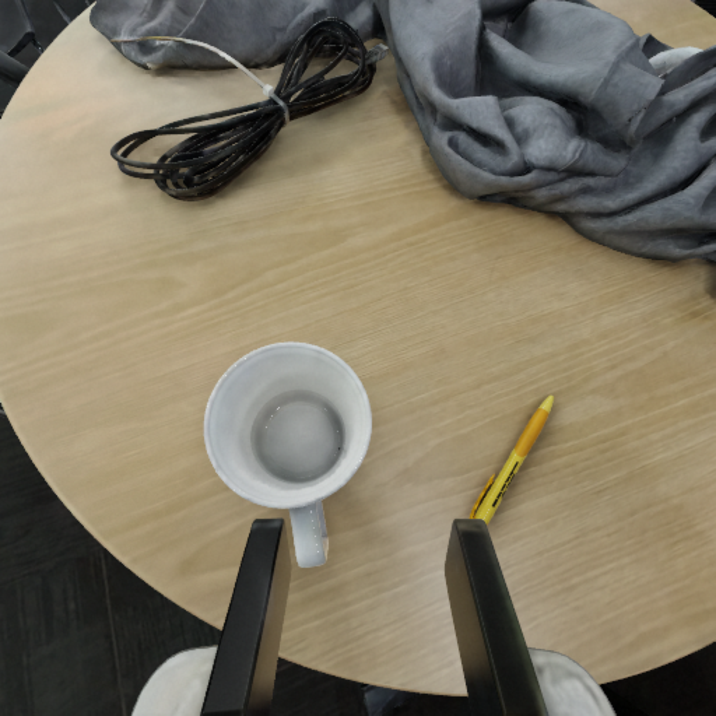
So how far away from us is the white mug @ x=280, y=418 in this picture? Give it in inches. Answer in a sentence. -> The white mug @ x=280, y=418 lies at roughly 11.8in from the camera.
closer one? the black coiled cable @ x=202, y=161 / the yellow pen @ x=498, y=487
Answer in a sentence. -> Of the two, the black coiled cable @ x=202, y=161 and the yellow pen @ x=498, y=487, the one nearest the camera is the yellow pen.
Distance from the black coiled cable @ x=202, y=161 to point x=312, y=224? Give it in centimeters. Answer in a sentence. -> The real-world distance between point x=312, y=224 and the black coiled cable @ x=202, y=161 is approximately 10.7cm.
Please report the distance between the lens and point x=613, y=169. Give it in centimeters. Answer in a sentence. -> The z-distance from the camera to point x=613, y=169 is 33.7cm.
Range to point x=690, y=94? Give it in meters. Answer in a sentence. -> From the viewpoint of this photo, point x=690, y=94 is 0.327m away.
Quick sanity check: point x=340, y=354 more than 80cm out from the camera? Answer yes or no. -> no
